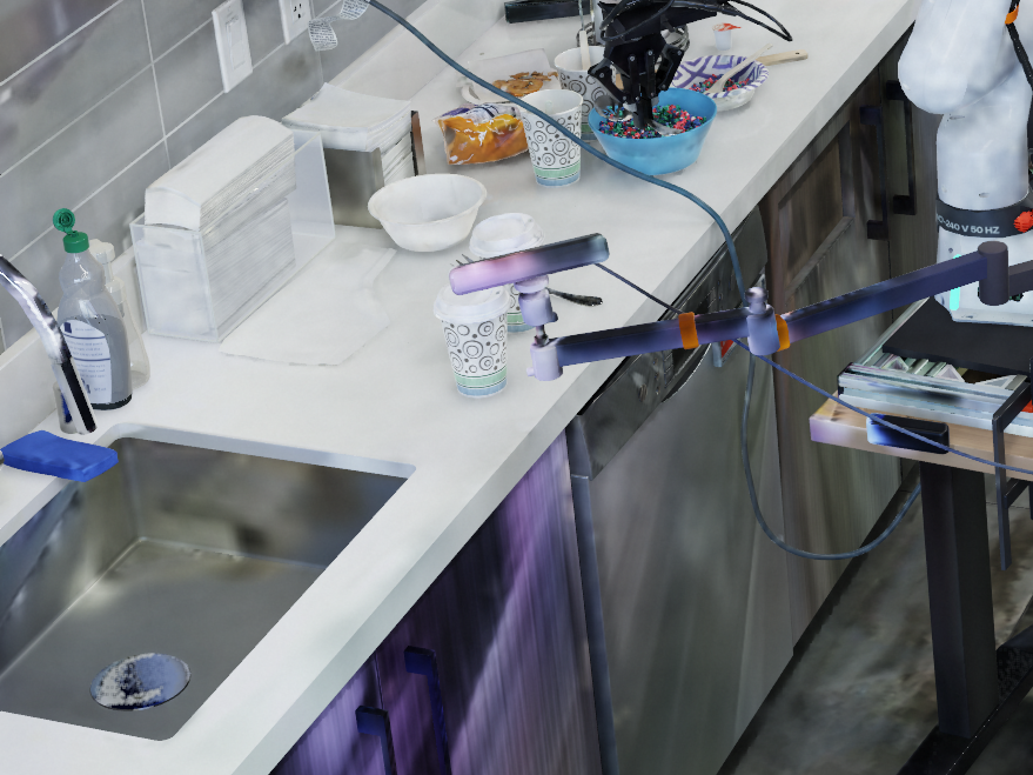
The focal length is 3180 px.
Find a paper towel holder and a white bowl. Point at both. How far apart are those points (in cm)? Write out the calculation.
Paper towel holder: at (255, 235), depth ~ 399.9 cm
White bowl: at (416, 212), depth ~ 420.5 cm
Offset across the image ~ 19.3 cm
Depth offset = 420.5 - 399.9 = 20.6 cm
Straight-line distance = sqrt(offset across the image**2 + depth offset**2) = sqrt(19.3**2 + 20.6**2) = 28.2 cm
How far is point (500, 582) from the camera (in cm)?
365.7
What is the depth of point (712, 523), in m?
4.233
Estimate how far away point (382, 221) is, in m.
4.096
